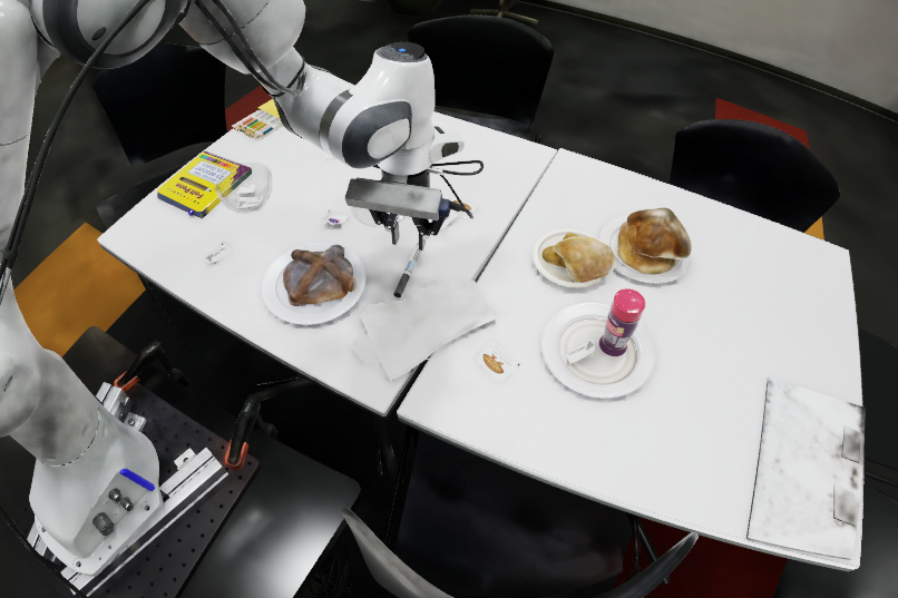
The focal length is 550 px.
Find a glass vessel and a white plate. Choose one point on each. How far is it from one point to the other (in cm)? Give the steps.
Glass vessel: pixel (244, 206), depth ≈ 100.5 cm
White plate: pixel (627, 369), depth ≈ 86.6 cm
Difference in the image plane ≈ 76.7 cm
Depth difference = 100.5 − 86.6 = 13.9 cm
Distance = √(difference in the image plane² + depth difference²) = √(76.7² + 13.9²) = 77.9 cm
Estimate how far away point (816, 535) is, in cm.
65.2
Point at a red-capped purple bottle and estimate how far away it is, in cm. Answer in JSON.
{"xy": [622, 335], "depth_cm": 83.3}
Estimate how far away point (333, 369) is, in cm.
81.5
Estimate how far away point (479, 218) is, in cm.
109.5
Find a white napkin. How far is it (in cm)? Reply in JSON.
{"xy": [396, 351], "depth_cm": 84.8}
